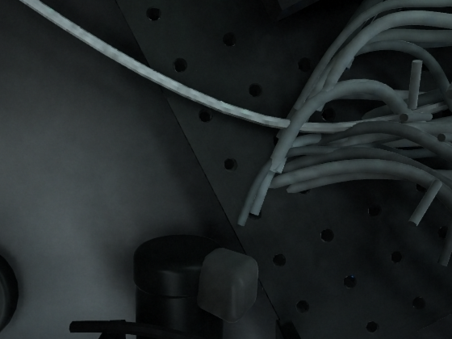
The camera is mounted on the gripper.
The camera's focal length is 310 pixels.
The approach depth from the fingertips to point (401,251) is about 0.5cm.
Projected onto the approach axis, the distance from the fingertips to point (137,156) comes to 1.6cm.
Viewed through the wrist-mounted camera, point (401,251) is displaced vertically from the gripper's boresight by 3.7cm up.
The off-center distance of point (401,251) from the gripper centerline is 9.6cm right.
